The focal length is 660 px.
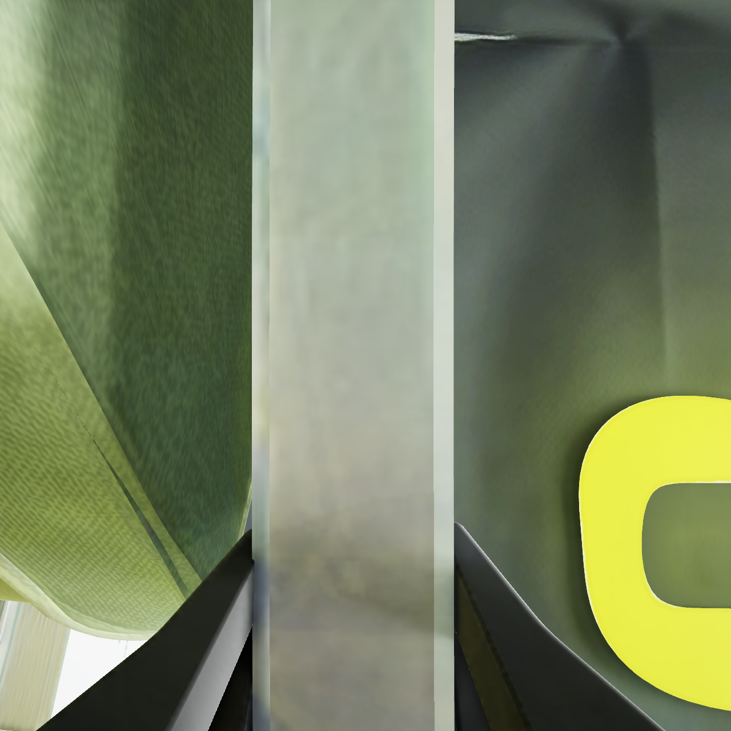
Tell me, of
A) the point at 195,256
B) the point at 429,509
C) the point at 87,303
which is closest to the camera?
the point at 429,509

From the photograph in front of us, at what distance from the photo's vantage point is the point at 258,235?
9.7 cm

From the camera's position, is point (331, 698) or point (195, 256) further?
point (195, 256)

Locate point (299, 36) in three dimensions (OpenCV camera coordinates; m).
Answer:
(-0.010, -0.048, 0.096)

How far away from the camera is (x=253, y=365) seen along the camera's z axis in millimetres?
97

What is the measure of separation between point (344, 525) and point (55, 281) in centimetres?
6.1

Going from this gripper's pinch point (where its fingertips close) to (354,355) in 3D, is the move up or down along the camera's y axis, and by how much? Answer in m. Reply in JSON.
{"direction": "up", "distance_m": 0.034}

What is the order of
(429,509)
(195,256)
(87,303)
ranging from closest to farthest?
(429,509) → (87,303) → (195,256)

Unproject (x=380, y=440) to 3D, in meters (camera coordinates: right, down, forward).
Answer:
(0.002, 0.011, 0.092)

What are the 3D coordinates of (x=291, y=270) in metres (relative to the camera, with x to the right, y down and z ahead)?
(-0.011, -0.014, 0.096)

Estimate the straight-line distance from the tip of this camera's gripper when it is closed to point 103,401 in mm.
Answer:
55

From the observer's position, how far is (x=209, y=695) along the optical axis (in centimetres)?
7.4

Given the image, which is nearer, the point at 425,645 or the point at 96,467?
the point at 425,645

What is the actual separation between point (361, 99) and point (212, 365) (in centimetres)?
11.3

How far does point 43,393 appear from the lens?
0.372 feet

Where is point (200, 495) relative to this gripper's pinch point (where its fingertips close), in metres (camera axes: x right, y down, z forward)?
(-0.045, 0.005, 0.073)

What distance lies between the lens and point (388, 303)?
9.2cm

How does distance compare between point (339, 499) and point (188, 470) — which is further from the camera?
point (188, 470)

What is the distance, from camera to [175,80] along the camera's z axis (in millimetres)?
148

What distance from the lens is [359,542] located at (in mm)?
93

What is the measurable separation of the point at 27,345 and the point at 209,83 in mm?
96

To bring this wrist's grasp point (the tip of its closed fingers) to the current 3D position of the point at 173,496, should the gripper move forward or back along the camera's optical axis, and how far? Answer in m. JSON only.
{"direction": "forward", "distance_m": 0.052}

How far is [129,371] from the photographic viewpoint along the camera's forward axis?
135 mm

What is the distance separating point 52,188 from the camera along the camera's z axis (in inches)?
4.10

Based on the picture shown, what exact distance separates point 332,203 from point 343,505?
4.3 cm

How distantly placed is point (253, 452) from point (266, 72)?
0.185 ft
